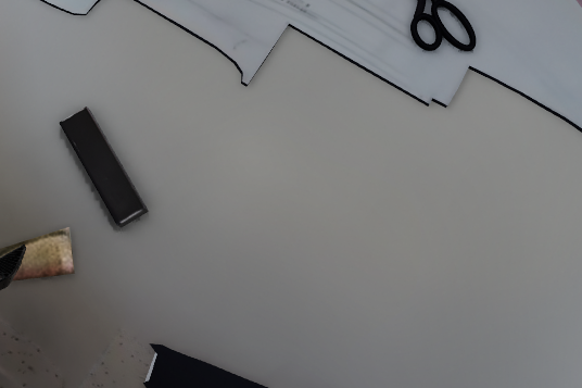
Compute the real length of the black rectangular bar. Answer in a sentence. Along its longest axis, the black rectangular bar measures 160 mm.
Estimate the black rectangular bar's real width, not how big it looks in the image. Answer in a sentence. The black rectangular bar is approximately 42 mm in width.
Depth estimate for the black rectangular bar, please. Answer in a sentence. As far as I can tell, the black rectangular bar is 990 mm from the camera.
